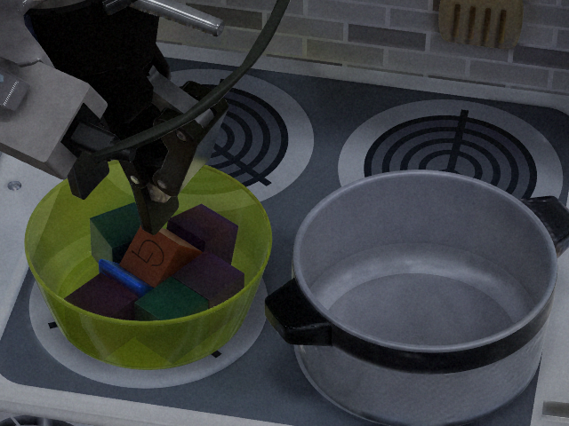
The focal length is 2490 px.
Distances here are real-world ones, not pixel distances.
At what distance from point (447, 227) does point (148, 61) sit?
8.91 inches

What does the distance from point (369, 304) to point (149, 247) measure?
11.4cm

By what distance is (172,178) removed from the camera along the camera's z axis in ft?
3.628

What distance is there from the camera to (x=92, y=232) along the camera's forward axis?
48.76 inches

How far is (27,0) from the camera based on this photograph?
101.3 cm

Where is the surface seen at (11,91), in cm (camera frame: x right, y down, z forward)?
(-10.7, -4.7, 97.3)

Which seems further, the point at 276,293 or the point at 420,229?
the point at 420,229

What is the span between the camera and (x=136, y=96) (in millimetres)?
1077

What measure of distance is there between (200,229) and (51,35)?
213mm

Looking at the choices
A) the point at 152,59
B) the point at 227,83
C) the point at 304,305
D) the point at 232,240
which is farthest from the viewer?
the point at 232,240

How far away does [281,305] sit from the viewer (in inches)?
45.28

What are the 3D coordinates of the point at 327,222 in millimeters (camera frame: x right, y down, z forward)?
(21, 5, 1208)

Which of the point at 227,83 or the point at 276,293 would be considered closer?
the point at 227,83

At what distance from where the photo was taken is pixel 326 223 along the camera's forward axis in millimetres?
1208

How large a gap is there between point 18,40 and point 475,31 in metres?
0.398

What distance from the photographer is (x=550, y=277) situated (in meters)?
1.162

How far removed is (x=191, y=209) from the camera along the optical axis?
1239mm

